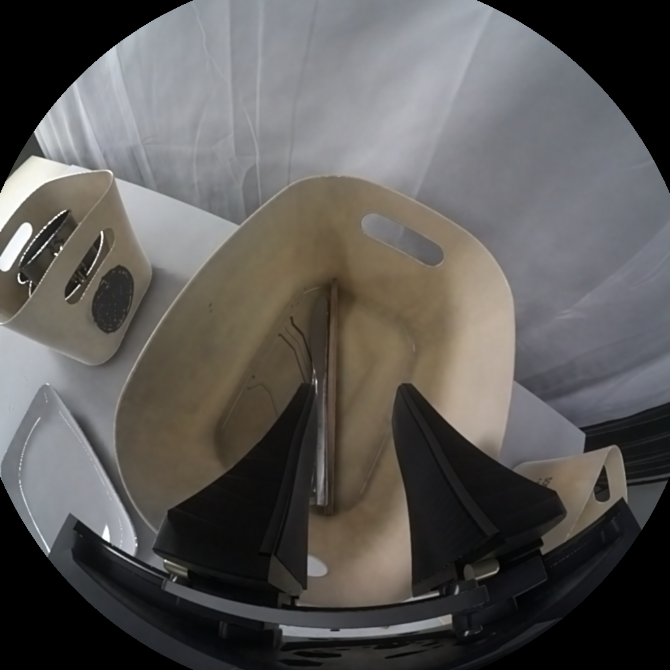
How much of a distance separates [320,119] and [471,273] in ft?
0.741

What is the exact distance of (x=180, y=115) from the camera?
0.747 feet

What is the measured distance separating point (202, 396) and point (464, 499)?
16.8cm

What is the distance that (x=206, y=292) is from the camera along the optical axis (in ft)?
0.395

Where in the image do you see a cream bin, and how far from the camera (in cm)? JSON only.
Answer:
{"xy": [70, 330], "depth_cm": 13.1}

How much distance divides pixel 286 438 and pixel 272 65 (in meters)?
0.331

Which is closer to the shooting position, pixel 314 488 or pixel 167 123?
pixel 314 488

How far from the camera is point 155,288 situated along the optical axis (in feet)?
0.819

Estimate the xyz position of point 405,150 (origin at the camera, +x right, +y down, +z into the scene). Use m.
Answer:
(0.067, -0.175, 0.186)

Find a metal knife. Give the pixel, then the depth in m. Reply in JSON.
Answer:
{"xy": [320, 345], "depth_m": 0.248}

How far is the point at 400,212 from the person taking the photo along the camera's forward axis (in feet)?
0.578

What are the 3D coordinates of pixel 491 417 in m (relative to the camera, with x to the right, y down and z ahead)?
(0.090, 0.047, 0.119)

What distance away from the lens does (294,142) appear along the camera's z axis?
0.786ft

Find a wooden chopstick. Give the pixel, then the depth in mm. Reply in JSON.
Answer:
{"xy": [330, 437], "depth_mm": 208}

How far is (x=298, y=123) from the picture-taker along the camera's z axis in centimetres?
21.4

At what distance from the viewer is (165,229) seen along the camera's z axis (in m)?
0.285

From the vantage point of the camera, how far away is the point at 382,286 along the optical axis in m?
0.252

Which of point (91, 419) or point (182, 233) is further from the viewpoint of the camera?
point (182, 233)

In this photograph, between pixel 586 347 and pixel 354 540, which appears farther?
pixel 586 347

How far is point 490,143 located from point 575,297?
0.211 metres
